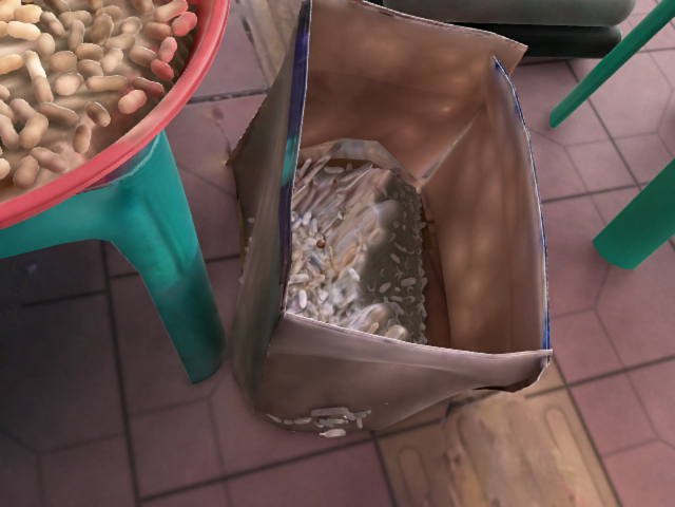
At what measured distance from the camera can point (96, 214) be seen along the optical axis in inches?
19.33

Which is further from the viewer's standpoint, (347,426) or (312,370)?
(347,426)

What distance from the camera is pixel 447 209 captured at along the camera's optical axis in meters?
0.98

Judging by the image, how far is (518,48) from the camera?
0.78 m

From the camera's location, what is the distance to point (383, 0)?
106.5cm

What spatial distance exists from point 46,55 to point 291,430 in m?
0.55

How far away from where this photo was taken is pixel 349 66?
0.85 m

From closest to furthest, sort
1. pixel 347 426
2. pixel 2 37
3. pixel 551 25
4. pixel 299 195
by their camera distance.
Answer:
1. pixel 2 37
2. pixel 347 426
3. pixel 299 195
4. pixel 551 25

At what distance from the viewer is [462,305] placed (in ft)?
2.94

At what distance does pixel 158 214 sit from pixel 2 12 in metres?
0.19

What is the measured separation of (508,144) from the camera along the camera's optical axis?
76.6 cm

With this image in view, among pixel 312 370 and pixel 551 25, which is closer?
pixel 312 370

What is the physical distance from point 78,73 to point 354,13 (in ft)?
1.34

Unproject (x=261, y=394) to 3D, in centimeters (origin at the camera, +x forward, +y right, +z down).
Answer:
(75.7, -9.3, 17.1)

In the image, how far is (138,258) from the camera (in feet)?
1.83

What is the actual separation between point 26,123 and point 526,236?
0.51 meters

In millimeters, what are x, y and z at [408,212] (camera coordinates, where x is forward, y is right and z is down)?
(954, 109, -62)
